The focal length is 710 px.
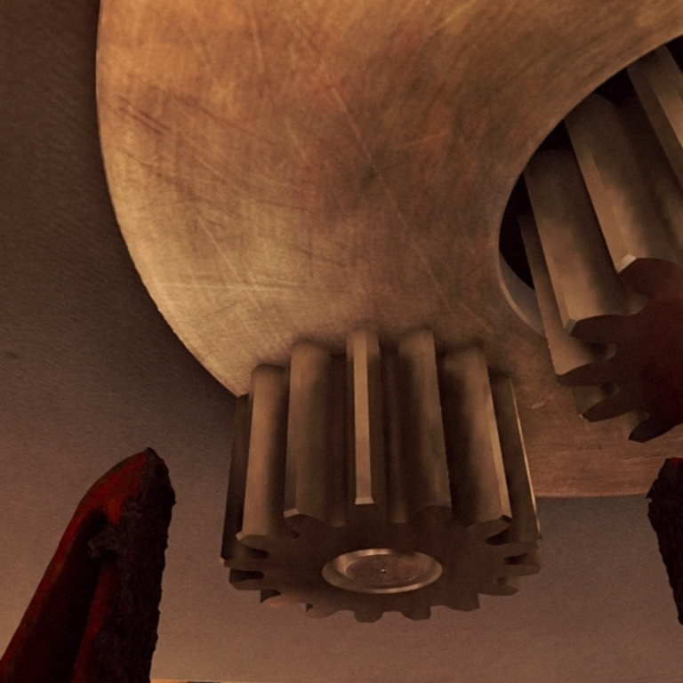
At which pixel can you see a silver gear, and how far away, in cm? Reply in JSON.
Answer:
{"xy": [328, 417], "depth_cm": 9.1}

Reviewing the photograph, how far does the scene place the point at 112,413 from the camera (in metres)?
0.124

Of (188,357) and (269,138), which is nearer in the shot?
(269,138)

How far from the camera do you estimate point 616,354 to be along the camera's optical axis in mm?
70

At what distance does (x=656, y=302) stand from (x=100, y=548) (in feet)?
0.221

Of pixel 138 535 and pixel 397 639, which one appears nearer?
pixel 138 535

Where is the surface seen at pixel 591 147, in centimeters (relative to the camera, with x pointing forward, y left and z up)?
(6.9, -2.5, 1.9)

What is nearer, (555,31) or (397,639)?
(555,31)

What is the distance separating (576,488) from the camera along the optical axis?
13.0cm

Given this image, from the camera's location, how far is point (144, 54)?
0.064 m

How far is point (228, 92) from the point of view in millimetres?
67

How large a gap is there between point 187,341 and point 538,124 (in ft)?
0.173

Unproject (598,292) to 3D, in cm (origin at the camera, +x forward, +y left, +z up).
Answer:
(6.7, -2.5, 0.5)

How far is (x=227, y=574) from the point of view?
184 millimetres

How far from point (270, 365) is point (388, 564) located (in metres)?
0.031

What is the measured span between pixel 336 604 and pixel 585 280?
61mm

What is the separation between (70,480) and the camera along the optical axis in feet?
0.471

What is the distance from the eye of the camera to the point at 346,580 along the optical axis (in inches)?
3.89
